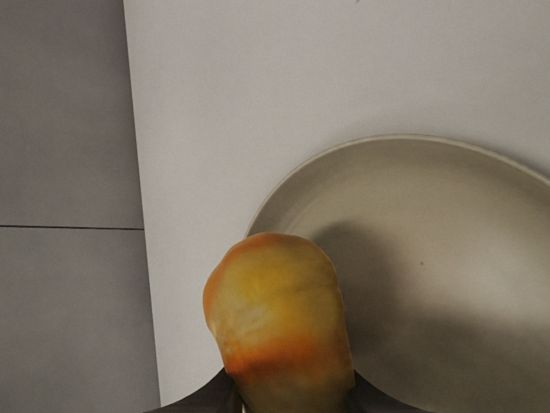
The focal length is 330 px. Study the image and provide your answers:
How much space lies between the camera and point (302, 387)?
0.111 m

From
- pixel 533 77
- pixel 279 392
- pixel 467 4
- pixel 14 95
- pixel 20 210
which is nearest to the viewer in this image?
pixel 279 392

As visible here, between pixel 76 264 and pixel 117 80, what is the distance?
0.790 feet

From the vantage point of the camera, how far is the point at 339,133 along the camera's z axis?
0.705ft

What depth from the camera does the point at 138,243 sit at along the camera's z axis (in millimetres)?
388

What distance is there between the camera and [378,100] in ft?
0.648

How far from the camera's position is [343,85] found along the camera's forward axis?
21.5 centimetres

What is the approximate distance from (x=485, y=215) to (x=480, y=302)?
4.0cm

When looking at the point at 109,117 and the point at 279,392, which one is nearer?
the point at 279,392

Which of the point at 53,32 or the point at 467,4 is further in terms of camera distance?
the point at 53,32

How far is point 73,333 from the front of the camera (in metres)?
0.315

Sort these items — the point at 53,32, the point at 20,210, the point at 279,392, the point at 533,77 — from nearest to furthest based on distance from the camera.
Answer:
the point at 279,392, the point at 533,77, the point at 20,210, the point at 53,32

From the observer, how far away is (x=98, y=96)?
40.8cm

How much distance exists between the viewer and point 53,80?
37.6cm

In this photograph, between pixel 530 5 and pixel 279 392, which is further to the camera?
pixel 530 5

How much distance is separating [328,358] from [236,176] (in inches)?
7.49

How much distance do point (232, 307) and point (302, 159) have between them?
0.133 meters

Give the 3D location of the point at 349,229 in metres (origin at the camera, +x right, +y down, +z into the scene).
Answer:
(0.045, 0.014, 0.202)

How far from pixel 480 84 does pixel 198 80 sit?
25.3 centimetres

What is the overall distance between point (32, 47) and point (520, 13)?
0.447m

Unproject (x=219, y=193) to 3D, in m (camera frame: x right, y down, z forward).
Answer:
(-0.049, -0.012, 0.297)

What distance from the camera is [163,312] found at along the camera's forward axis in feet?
1.147

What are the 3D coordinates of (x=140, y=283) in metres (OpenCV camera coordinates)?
(-0.150, 0.086, 0.375)
